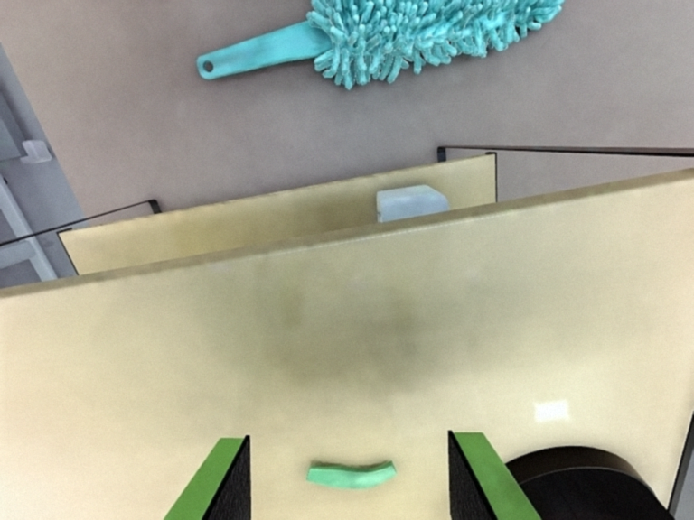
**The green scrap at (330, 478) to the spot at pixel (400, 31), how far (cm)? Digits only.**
39.8

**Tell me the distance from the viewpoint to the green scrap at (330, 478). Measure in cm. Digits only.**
13.4

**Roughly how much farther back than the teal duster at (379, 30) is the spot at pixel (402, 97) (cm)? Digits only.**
7.0

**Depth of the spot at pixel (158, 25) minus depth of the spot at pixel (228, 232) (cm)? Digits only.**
8.1

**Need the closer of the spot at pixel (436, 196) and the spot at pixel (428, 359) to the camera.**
spot at pixel (428, 359)

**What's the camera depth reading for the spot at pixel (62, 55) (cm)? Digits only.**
37.6

